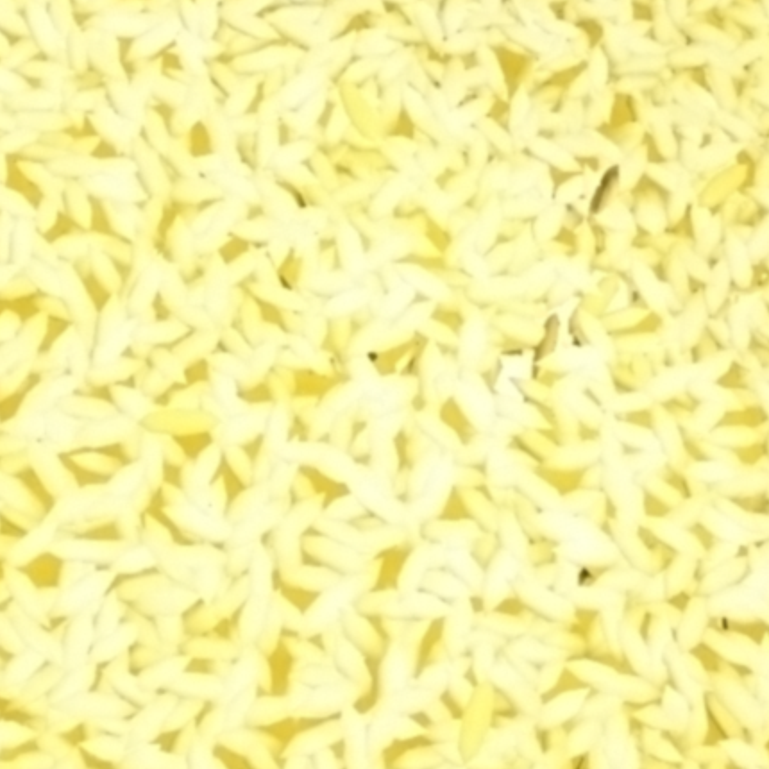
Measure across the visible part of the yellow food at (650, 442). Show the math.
True span ~ 2.5 cm
Opposite edges: (558, 349), (743, 535)
Span in the image = sqrt((743 - 558)**2 + (535 - 349)**2) = 262 px
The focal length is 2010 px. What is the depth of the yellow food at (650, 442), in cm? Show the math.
Distance from the camera = focal length * true span / span in the image = 2010 * 2.5 / 262 = 19.2 cm
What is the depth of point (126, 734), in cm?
17.4
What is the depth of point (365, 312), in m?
0.194
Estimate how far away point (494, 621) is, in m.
0.183
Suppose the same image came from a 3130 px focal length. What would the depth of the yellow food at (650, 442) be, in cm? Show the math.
Distance from the camera = focal length * true span / span in the image = 3130 * 2.5 / 262 = 29.9 cm
